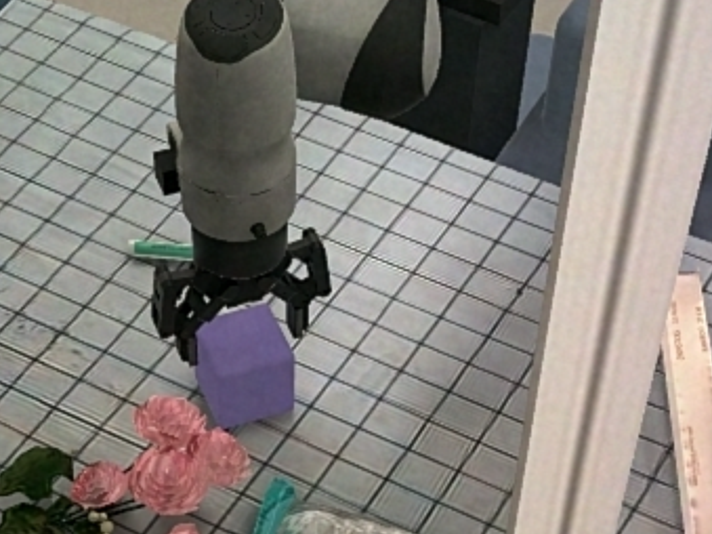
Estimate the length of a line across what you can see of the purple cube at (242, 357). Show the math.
Actual span: about 9.5 cm
Endpoints: (229, 311), (260, 418)
Span in pixels = sqrt((260 - 229)^2 + (418 - 311)^2) = 111 px
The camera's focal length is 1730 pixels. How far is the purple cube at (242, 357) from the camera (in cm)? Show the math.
Distance from the camera = focal length * actual span / span in pixels = 1730 * 9.5 / 111 = 148.1 cm
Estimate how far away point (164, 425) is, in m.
1.366
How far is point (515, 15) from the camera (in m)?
1.917
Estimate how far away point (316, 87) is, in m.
1.272
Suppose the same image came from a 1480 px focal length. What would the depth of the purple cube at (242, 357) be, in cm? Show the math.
Distance from the camera = focal length * actual span / span in pixels = 1480 * 9.5 / 111 = 126.7 cm
